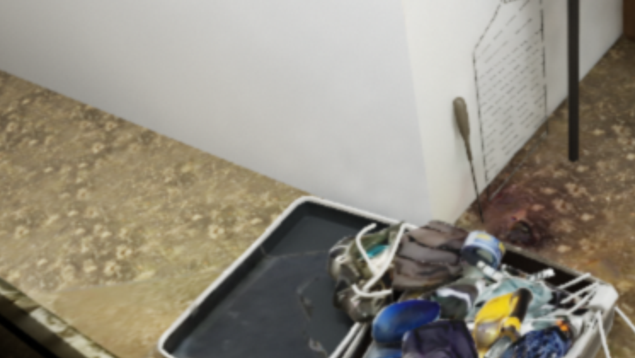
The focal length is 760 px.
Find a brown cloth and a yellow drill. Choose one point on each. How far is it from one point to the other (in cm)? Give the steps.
Brown cloth: at (441, 242), depth ≈ 194.7 cm
Yellow drill: at (506, 309), depth ≈ 168.1 cm
Difference in the image plane ≈ 17.5 cm
Depth difference = 194.7 − 168.1 = 26.6 cm
Total distance = √(difference in the image plane² + depth difference²) = √(17.5² + 26.6²) = 31.8 cm
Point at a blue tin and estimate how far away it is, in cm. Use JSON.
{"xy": [484, 246], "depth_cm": 186.4}
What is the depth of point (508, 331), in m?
1.584
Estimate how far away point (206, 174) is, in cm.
259.0
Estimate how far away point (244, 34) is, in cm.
214.0
